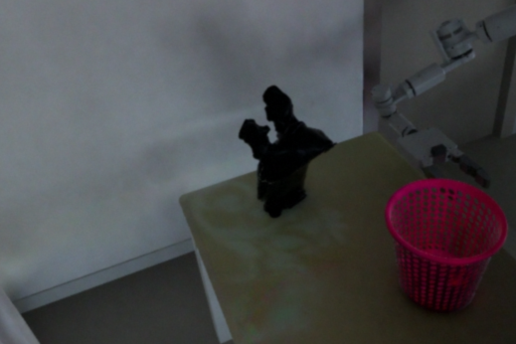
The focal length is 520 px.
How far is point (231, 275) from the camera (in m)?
1.49
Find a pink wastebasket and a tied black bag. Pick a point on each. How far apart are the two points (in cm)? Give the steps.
Pink wastebasket: at (437, 273), depth ≈ 120.8 cm
Tied black bag: at (278, 165), depth ≈ 149.4 cm
Gap in the image plane ≈ 42.6 cm
Depth gap = 149.4 - 120.8 = 28.6 cm
Total distance = √(gap in the image plane² + depth gap²) = √(42.6² + 28.6²) = 51.3 cm
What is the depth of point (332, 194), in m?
1.73
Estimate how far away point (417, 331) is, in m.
1.29
